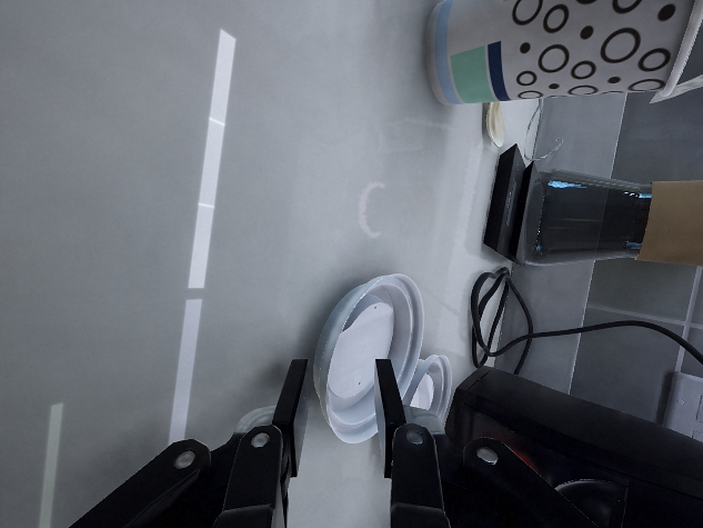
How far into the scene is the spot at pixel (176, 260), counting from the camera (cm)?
9.0 centimeters.
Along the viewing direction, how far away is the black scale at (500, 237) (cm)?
31.9 centimeters.
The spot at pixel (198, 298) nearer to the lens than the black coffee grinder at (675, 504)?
Yes.
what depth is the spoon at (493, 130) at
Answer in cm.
29.0 centimeters.
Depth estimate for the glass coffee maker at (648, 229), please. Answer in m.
0.305 meters.
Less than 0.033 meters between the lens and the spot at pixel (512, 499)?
No.
